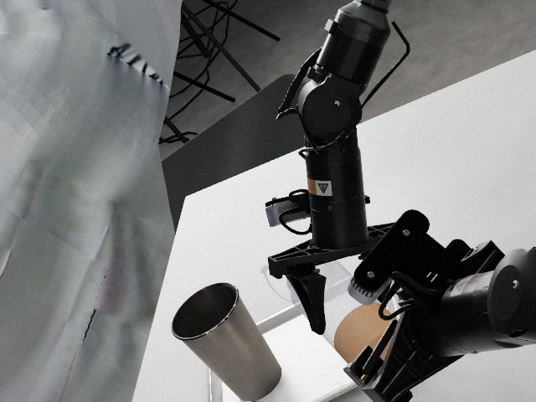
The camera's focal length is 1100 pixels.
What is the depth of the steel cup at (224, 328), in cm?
126.1
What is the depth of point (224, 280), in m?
1.502
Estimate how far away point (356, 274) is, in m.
0.810
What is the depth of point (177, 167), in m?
3.054
